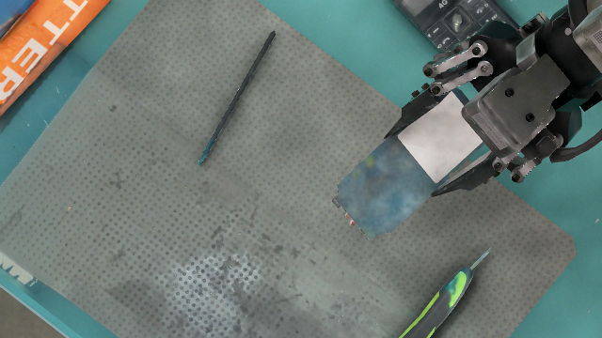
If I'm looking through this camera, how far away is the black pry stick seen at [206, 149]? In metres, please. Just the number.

1.6

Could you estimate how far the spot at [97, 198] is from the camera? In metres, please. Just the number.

1.6

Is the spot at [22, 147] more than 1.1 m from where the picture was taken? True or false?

true

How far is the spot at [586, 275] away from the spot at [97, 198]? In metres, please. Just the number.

0.3

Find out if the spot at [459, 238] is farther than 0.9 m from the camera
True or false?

true

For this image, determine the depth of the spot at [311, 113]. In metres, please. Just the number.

1.6

